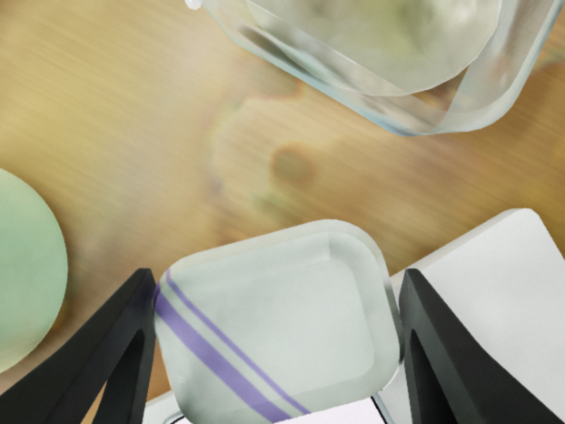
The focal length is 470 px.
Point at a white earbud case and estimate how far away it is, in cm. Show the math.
Location: (279, 352)
Edges: (162, 357), (394, 295)
Size in pixels = sqrt((394 - 162)^2 + (357 - 295)^2) = 240 px
Actual size: about 5.9 cm
Distance from the camera = focal length * actual size / size in pixels = 470 * 5.9 / 240 = 11.6 cm
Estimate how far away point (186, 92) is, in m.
0.174
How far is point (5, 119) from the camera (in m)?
0.175
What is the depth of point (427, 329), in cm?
10.3
